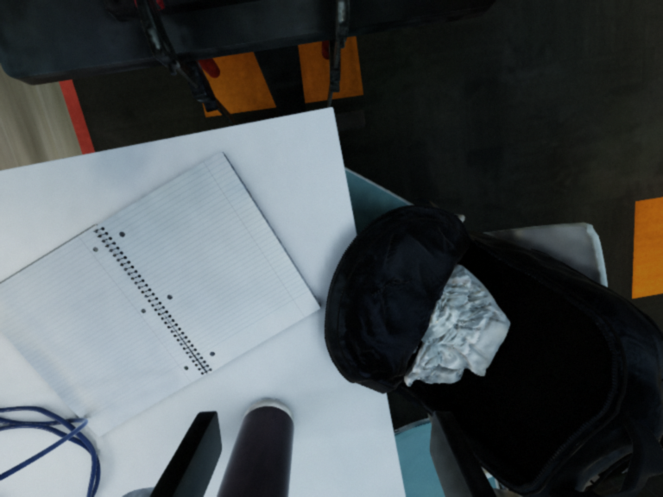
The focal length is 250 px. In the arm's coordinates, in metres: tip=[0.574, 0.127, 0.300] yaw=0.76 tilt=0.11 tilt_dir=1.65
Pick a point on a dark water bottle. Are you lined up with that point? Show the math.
Dark water bottle: pixel (255, 441)
Where the gripper would land: (317, 264)
Error right in the image ≈ -0.086 m
Error up in the image ≈ -0.223 m
Image right, in the arm's axes = (cos(yaw), sin(yaw)) = (cos(0.76), sin(0.76)) = (0.725, 0.689)
Image up, in the arm's axes = (-sin(yaw), cos(yaw)) = (-0.689, 0.725)
Move = error right × image right + error up × image up = -0.086 × (0.725, 0.689) + (-0.223) × (-0.689, 0.725) = (0.091, -0.221) m
Goal = tip + move = (0.574, 0.127) + (0.091, -0.221) = (0.665, -0.094) m
Length of the move = √(0.091² + (-0.221)²) = 0.239 m
Lined up (within 0.02 m)? 0.239 ≥ 0.02, so no
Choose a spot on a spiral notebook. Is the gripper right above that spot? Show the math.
Spiral notebook: pixel (85, 317)
Where the gripper would land: (317, 264)
Error right in the image ≈ -0.340 m
Error up in the image ≈ -0.074 m
Image right, in the arm's axes = (cos(yaw), sin(yaw)) = (cos(0.76), sin(0.76)) = (0.725, 0.689)
Image up, in the arm's axes = (-sin(yaw), cos(yaw)) = (-0.689, 0.725)
Move = error right × image right + error up × image up = -0.340 × (0.725, 0.689) + (-0.074) × (-0.689, 0.725) = (-0.196, -0.288) m
Goal = tip + move = (0.574, 0.127) + (-0.196, -0.288) = (0.378, -0.161) m
Length of the move = √((-0.196)² + (-0.288)²) = 0.348 m
Lined up (within 0.02 m)? 0.348 ≥ 0.02, so no
